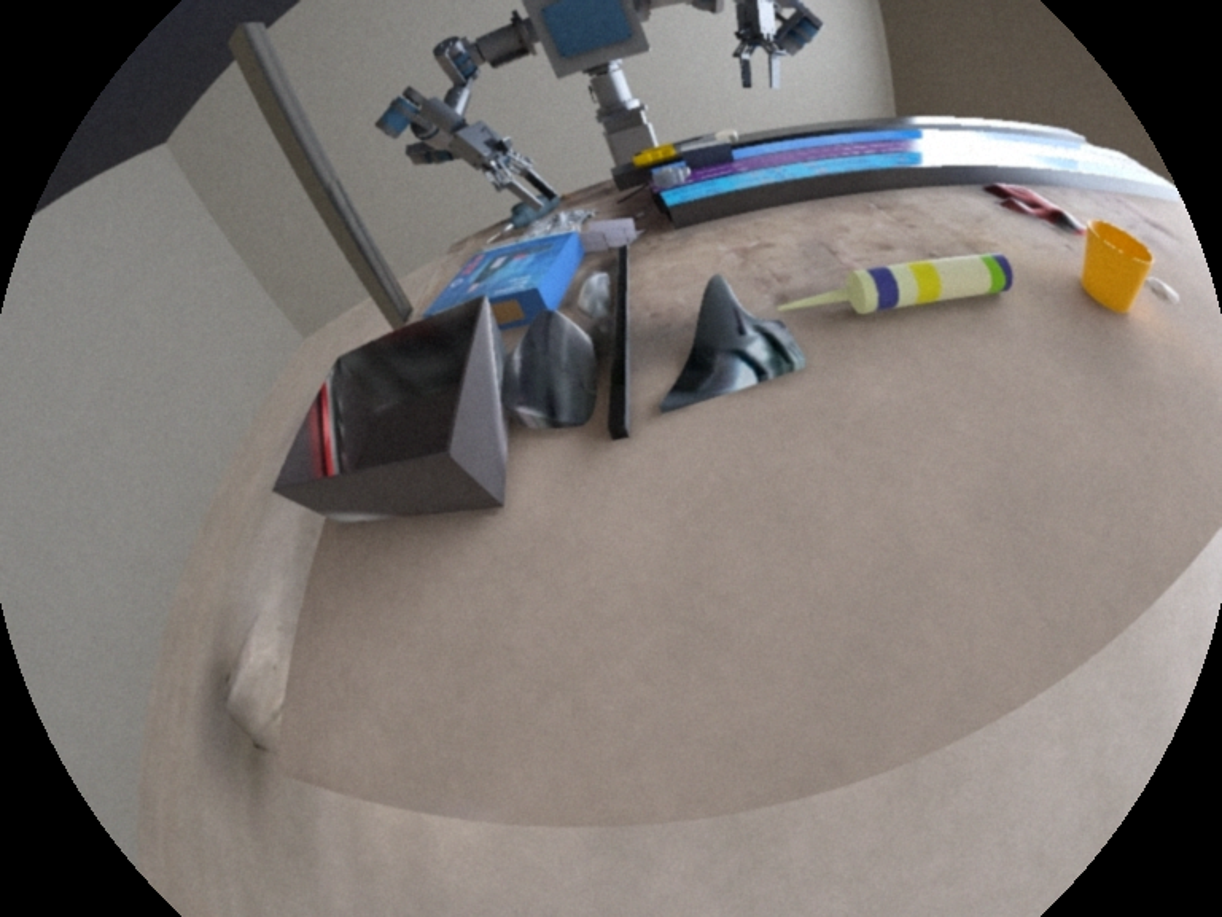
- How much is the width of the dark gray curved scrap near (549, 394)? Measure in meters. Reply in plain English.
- roughly 0.099 m
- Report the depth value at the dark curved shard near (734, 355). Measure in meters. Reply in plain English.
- Around 0.387 m.
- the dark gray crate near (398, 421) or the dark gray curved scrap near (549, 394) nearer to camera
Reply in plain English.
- Should be the dark gray curved scrap.
